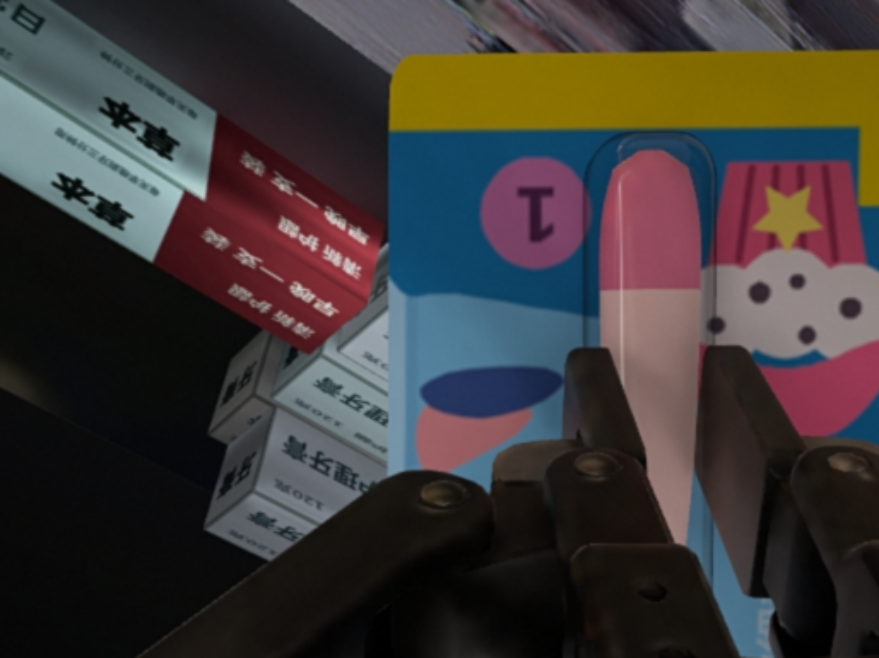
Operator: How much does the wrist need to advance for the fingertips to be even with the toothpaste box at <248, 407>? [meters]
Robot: 0.267 m
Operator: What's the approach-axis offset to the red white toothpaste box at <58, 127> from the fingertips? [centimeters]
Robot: 21.4 cm
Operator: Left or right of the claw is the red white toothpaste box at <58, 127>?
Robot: left
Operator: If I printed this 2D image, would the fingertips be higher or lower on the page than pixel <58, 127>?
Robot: lower
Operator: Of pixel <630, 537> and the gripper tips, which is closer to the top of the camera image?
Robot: the gripper tips
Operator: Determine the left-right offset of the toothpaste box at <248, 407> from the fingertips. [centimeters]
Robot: left 11.9 cm
